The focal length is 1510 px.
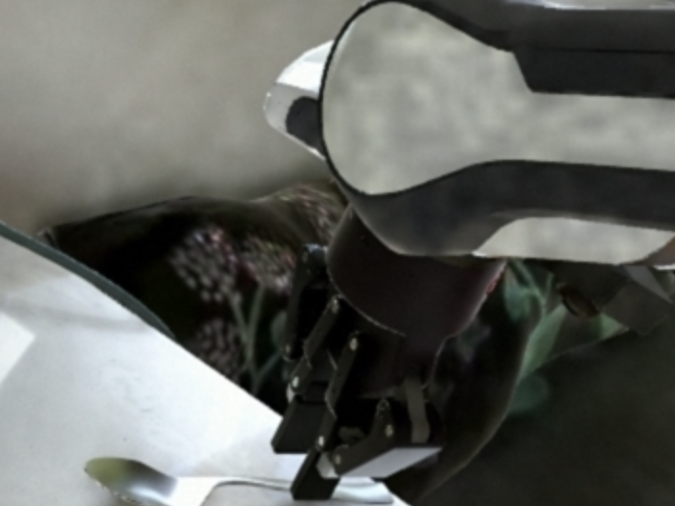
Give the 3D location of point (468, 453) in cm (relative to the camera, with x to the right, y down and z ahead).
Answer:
(12.9, 19.8, 149.3)

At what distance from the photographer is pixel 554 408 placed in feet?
5.911

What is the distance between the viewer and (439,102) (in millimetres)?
463

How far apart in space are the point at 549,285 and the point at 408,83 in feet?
3.959

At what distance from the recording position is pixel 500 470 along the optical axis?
163.4cm

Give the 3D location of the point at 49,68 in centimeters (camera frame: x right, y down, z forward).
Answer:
(-21.5, -13.7, 112.8)

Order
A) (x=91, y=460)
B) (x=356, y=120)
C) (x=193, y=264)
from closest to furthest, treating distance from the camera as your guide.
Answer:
1. (x=356, y=120)
2. (x=91, y=460)
3. (x=193, y=264)

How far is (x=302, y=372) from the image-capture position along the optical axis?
74.2 centimetres

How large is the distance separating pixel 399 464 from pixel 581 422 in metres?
1.134

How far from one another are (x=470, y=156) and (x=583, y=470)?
128.5 centimetres

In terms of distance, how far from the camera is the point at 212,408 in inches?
32.47

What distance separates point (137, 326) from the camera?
0.876 metres

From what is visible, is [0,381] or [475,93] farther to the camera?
[0,381]

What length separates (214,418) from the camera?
817 mm

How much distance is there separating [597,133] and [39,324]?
0.492 m

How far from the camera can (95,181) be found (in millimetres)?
1248

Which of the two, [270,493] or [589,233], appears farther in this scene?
[270,493]
